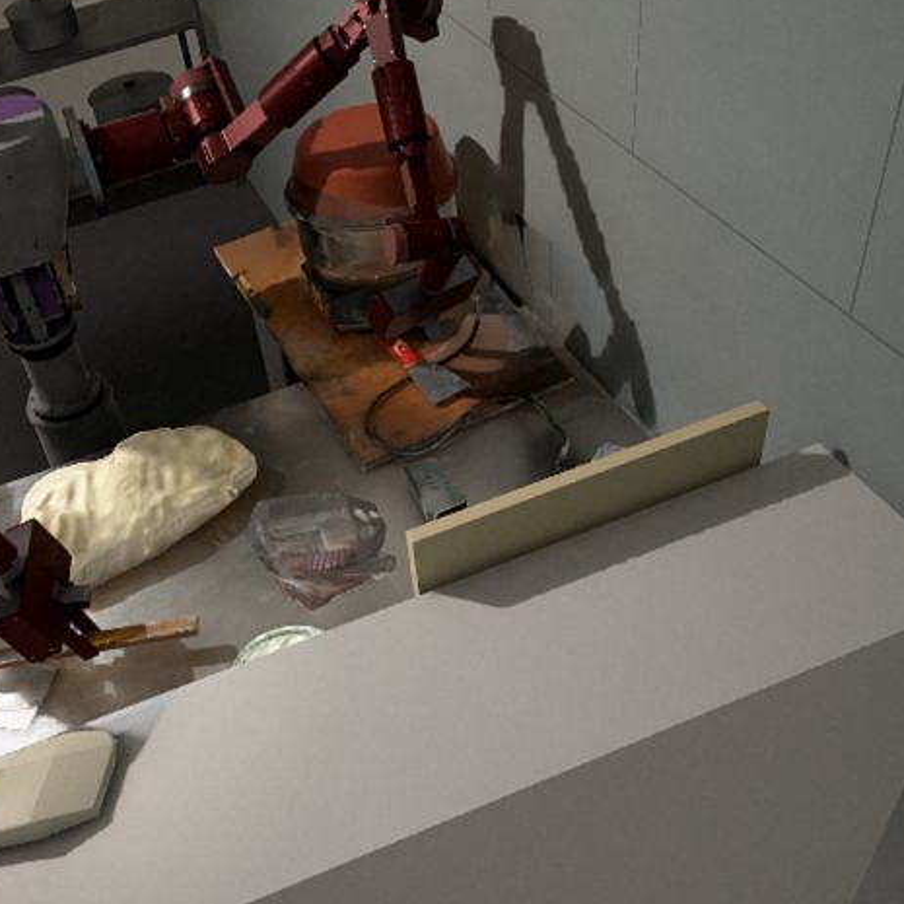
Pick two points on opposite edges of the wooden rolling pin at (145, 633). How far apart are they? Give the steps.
Actual size ≈ 14.9 cm
Edges: (89, 643), (202, 624)
Size in the image = sqrt((202 - 89)^2 + (643 - 624)^2) = 115 px
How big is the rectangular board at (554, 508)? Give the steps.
Actual size ≈ 41.6 cm
Edges: (410, 564), (765, 428)
Size in the image = sqrt((765 - 410)^2 + (564 - 428)^2) = 380 px
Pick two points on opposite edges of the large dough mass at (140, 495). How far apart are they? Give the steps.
Actual size ≈ 16.7 cm
Edges: (116, 447), (168, 548)
Size in the image = sqrt((168 - 116)^2 + (548 - 447)^2) = 114 px
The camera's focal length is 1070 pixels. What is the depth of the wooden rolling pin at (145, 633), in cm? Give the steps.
Depth = focal length * actual size / size in the image = 1070 * 14.9 / 115 = 138.6 cm
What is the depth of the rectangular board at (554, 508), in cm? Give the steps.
Depth = focal length * actual size / size in the image = 1070 * 41.6 / 380 = 117.1 cm
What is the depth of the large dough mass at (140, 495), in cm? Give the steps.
Depth = focal length * actual size / size in the image = 1070 * 16.7 / 114 = 156.7 cm
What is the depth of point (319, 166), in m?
1.707
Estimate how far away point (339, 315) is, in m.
1.839
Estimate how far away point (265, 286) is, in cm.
200.2
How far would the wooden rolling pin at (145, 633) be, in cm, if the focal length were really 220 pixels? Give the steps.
Depth = focal length * actual size / size in the image = 220 * 14.9 / 115 = 28.5 cm
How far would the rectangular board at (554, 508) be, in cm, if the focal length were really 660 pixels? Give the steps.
Depth = focal length * actual size / size in the image = 660 * 41.6 / 380 = 72.3 cm
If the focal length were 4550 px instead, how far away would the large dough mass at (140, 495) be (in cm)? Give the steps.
Depth = focal length * actual size / size in the image = 4550 * 16.7 / 114 = 666.5 cm
